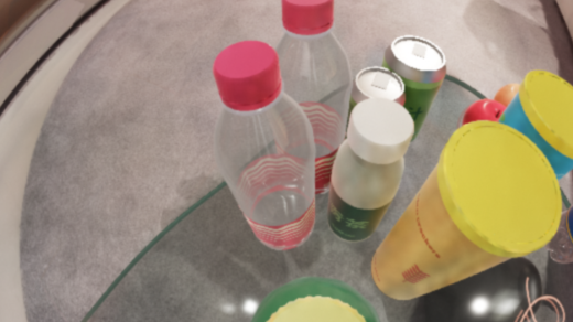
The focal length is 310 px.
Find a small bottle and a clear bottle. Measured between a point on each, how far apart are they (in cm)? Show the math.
Small bottle: pixel (385, 122), depth ≈ 17.5 cm
Clear bottle: pixel (253, 104), depth ≈ 13.0 cm
Gap across the image ≈ 6.9 cm
Depth gap = 17.5 − 13.0 = 4.5 cm
Straight-line distance = √(gap across the image² + depth gap²) = √(6.9² + 4.5²) = 8.2 cm
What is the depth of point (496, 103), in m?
0.312
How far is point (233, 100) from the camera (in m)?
0.128
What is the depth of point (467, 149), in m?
0.131
